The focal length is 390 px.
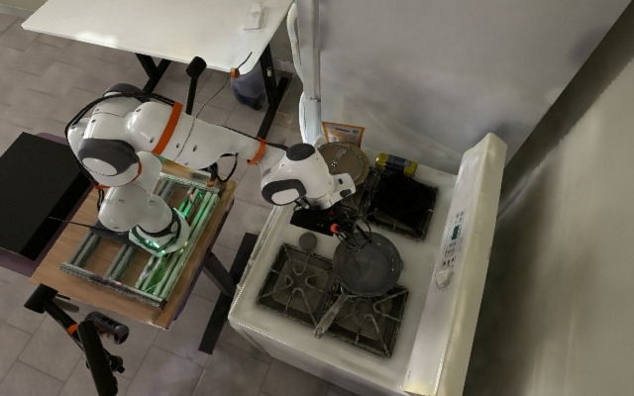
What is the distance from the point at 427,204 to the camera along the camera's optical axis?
4.264ft

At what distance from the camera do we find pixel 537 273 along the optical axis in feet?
3.33

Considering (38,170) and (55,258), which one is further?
(38,170)

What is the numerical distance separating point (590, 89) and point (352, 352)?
1.00 m

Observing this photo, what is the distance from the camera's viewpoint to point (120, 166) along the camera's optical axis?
32.31 inches

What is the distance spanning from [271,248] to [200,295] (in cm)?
105.1

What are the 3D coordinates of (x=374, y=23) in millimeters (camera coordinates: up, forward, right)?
(482, 1064, 160)

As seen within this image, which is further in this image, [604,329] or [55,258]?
[55,258]

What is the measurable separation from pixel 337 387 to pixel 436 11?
1.69 meters

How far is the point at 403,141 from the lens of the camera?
4.717 feet

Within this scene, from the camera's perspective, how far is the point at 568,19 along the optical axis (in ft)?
2.85

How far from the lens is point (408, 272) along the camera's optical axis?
4.050 ft

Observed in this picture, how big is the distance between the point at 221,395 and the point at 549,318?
62.25 inches

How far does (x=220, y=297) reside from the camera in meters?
2.03

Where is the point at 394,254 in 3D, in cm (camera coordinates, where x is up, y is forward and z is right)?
(-17.6, 119.3, 24.0)

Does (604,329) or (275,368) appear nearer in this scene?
(604,329)

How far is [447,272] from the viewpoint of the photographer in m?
0.99
